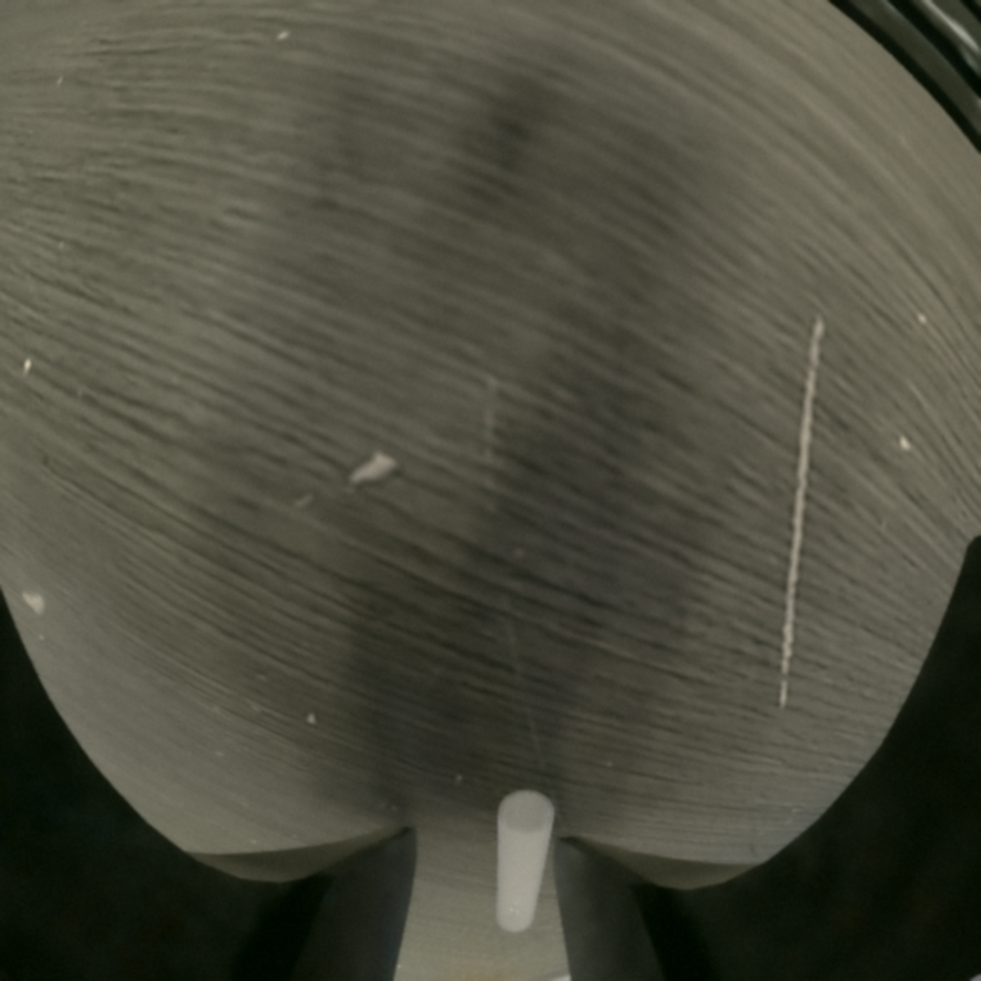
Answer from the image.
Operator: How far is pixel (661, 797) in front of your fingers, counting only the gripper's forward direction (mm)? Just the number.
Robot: 6
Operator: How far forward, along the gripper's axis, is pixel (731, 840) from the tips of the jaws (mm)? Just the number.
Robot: 12
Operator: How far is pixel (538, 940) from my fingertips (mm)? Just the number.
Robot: 118
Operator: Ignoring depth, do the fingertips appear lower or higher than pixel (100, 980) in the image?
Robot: higher
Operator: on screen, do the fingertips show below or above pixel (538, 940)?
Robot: above
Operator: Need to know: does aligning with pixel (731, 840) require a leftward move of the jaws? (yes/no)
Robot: no
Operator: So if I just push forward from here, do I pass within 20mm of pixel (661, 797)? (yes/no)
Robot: no
